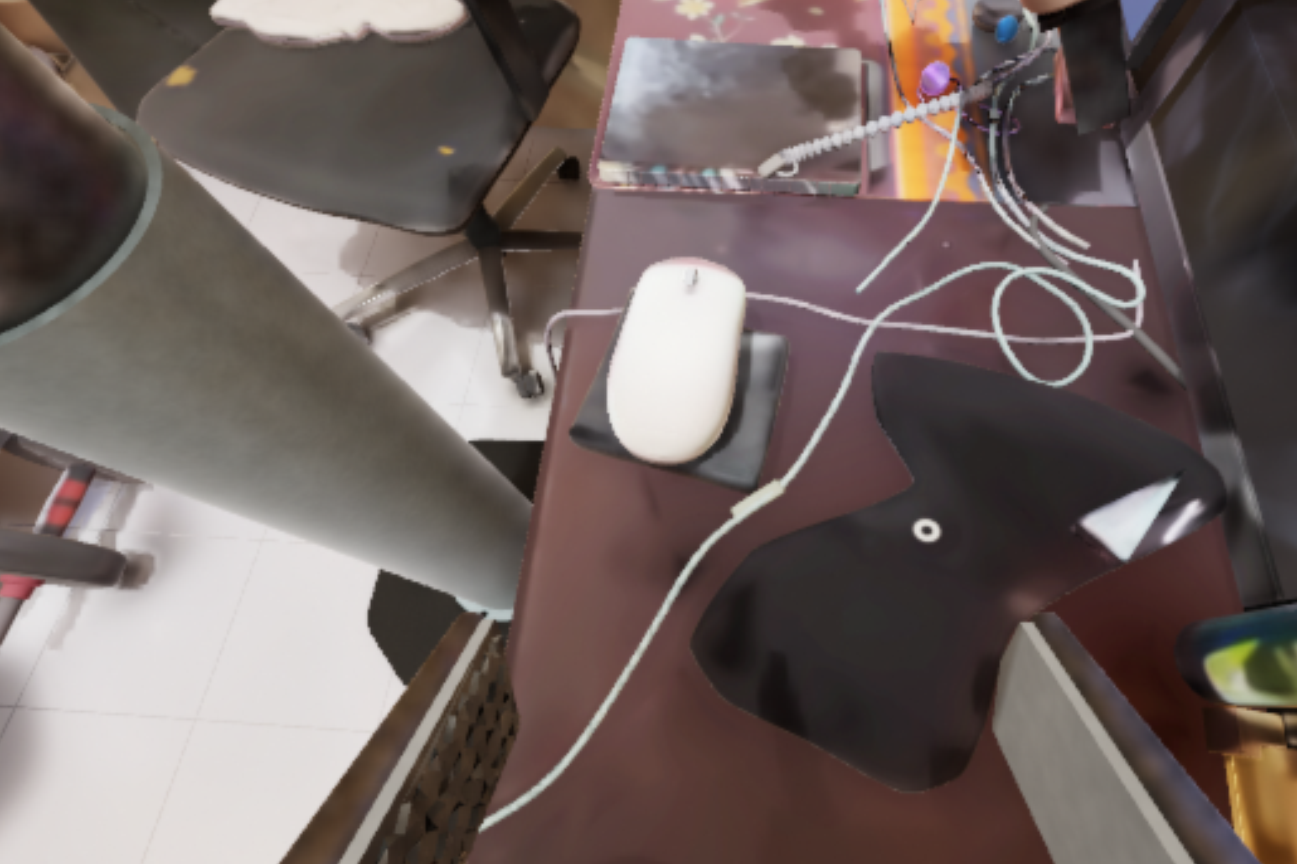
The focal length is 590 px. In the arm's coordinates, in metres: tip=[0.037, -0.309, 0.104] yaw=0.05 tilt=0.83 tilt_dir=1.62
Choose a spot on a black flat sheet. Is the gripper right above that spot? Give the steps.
Black flat sheet: pixel (781, 643)
Where the gripper would land: (743, 690)
Gap right in the image ≈ 0.018 m
Gap up in the image ≈ 0.021 m
Image right, in the arm's axes = (cos(yaw), sin(yaw)) = (cos(0.05), sin(0.05)) = (0.999, 0.050)
Image up, in the arm's axes = (-sin(yaw), cos(yaw)) = (-0.050, 0.999)
Move = gap right × image right + gap up × image up = 0.018 × (0.999, 0.050) + 0.021 × (-0.050, 0.999) = (0.017, 0.022) m
Target = tip + move = (0.037, -0.309) + (0.017, 0.022) = (0.054, -0.287) m
Distance to move = √(0.017² + 0.022²) = 0.028 m
Lined up (within 0.02 m)? 0.028 ≥ 0.02, so no
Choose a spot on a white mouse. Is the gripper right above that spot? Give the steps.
White mouse: pixel (676, 374)
Where the gripper would land: (743, 690)
Gap right in the image ≈ -0.032 m
Gap up in the image ≈ 0.138 m
Image right, in the arm's axes = (cos(yaw), sin(yaw)) = (cos(0.05), sin(0.05)) = (0.999, 0.050)
Image up, in the arm's axes = (-sin(yaw), cos(yaw)) = (-0.050, 0.999)
Move = gap right × image right + gap up × image up = -0.032 × (0.999, 0.050) + 0.138 × (-0.050, 0.999) = (-0.039, 0.136) m
Target = tip + move = (0.037, -0.309) + (-0.039, 0.136) = (-0.002, -0.173) m
Distance to move = √((-0.039)² + 0.136²) = 0.141 m
Lined up (within 0.02 m)? 0.141 ≥ 0.02, so no
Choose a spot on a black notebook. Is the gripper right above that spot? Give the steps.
Black notebook: pixel (711, 94)
Where the gripper would land: (743, 690)
Gap right in the image ≈ -0.022 m
Gap up in the image ≈ 0.398 m
Image right, in the arm's axes = (cos(yaw), sin(yaw)) = (cos(0.05), sin(0.05)) = (0.999, 0.050)
Image up, in the arm's axes = (-sin(yaw), cos(yaw)) = (-0.050, 0.999)
Move = gap right × image right + gap up × image up = -0.022 × (0.999, 0.050) + 0.398 × (-0.050, 0.999) = (-0.042, 0.397) m
Target = tip + move = (0.037, -0.309) + (-0.042, 0.397) = (-0.005, 0.088) m
Distance to move = √((-0.042)² + 0.397²) = 0.399 m
Lined up (within 0.02 m)? 0.399 ≥ 0.02, so no
